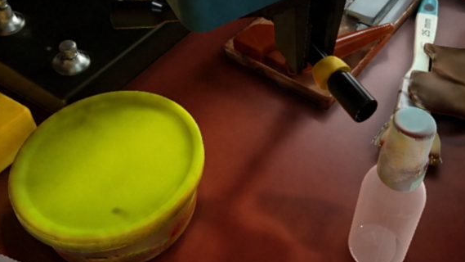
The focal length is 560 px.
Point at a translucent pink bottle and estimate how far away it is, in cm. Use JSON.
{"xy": [376, 247], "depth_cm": 27.2}
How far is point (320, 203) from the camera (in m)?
0.32
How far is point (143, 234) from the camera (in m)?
0.26
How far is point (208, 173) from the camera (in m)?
0.33
